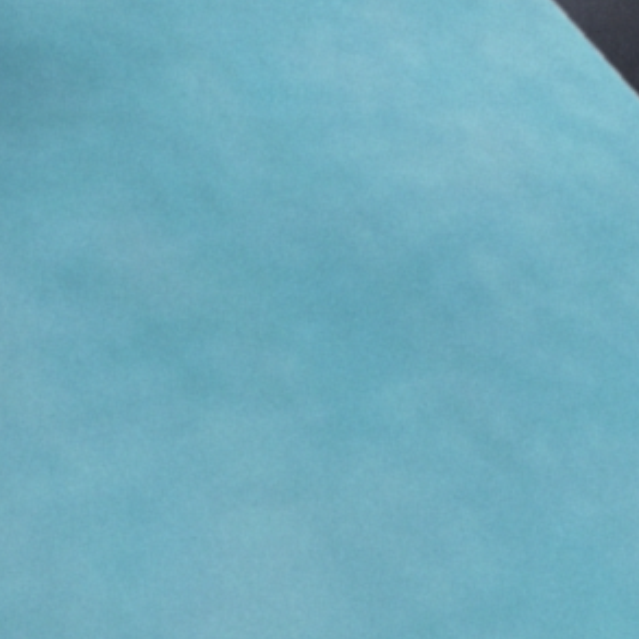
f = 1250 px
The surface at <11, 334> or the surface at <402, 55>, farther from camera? the surface at <402, 55>
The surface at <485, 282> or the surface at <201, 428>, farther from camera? the surface at <485, 282>
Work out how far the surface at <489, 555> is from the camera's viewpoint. 0.216 m
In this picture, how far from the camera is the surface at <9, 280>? 0.219 m
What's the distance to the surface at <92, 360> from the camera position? 0.214 m
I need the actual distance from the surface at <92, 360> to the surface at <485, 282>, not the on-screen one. 0.088 m
